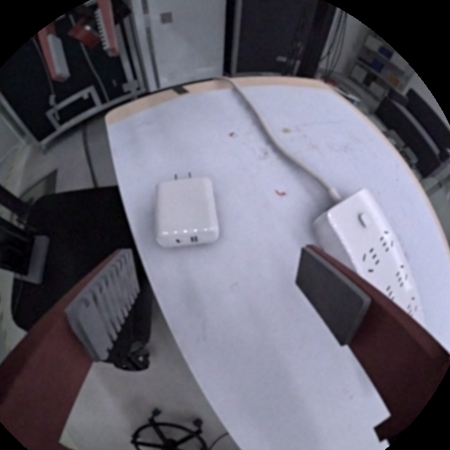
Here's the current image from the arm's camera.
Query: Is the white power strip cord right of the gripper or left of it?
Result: Easy: right.
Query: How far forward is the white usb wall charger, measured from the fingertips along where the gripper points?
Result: I'd say 6.2 centimeters.
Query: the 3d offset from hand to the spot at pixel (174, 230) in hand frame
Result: 2.7 centimeters to the left, 0.0 centimeters up and 5.9 centimeters forward in the gripper frame.
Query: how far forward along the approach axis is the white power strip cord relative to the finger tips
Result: 11.7 centimeters or so.
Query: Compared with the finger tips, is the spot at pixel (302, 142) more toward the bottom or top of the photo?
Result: The spot at pixel (302, 142) is closer to the top edge than the finger tips.
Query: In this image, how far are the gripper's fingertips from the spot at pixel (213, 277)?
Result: 7.5 centimeters away.
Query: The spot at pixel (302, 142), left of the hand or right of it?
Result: I'm going with right.
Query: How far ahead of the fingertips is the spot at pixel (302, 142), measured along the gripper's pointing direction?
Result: 16.4 centimeters more.
